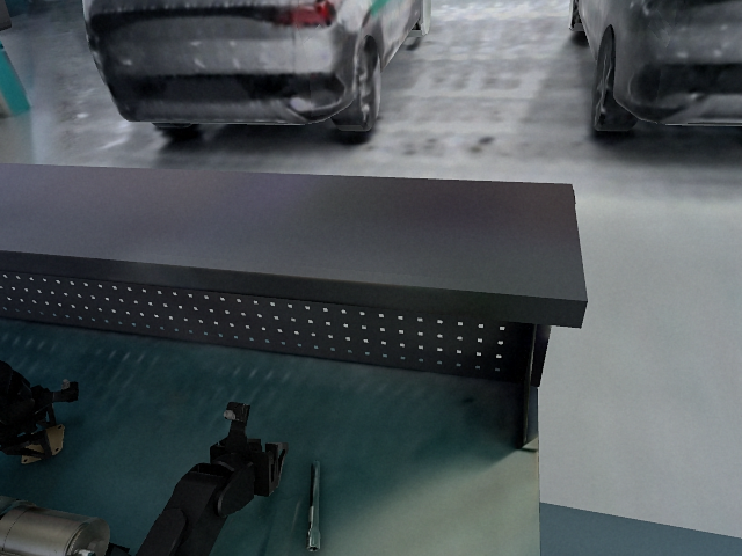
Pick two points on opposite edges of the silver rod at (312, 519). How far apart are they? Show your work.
True size ≈ 14.4 cm
Edge pixels: (312, 461), (312, 551)
Size in the image = 551 − 461 = 90 px
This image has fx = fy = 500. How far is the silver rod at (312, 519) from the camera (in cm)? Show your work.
Distance = focal length × true size / size in the image = 500 × 14.4 / 90 = 80.0 cm
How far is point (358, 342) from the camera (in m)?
1.023
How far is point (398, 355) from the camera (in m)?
1.019
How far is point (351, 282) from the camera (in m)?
0.614
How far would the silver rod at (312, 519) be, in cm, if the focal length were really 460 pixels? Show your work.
Distance = focal length × true size / size in the image = 460 × 14.4 / 90 = 73.6 cm
